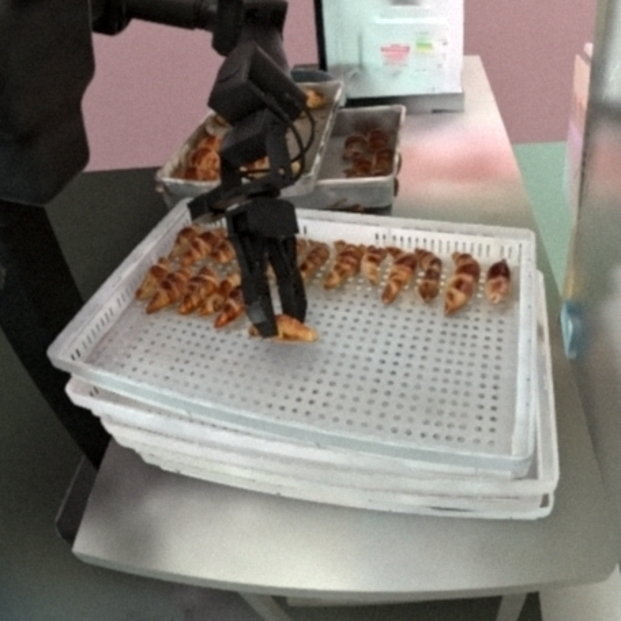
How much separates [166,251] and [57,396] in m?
0.648

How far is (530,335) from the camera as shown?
2.151 ft

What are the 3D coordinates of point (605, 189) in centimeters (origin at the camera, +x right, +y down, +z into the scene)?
(39.0, -15.1, 66.9)

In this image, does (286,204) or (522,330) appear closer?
(522,330)

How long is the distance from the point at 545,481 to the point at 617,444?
144 millimetres

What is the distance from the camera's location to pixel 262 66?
0.711m

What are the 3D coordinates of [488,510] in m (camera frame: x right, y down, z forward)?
(0.204, 0.258, 0.665)

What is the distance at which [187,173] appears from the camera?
1003 millimetres

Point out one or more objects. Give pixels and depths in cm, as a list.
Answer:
- white perforated tray (386, 443): 56.9 cm
- boxy appliance (380, 53): 155.2 cm

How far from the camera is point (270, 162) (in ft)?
2.264

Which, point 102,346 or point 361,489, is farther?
point 102,346

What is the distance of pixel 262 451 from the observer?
70.4cm

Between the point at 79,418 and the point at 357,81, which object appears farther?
the point at 357,81

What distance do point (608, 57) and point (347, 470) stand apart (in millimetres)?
622

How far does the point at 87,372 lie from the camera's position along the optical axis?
0.703 meters

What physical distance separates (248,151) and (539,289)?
19.45 inches

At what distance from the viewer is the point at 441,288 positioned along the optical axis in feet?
2.672

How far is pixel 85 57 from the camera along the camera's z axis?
2.833 feet
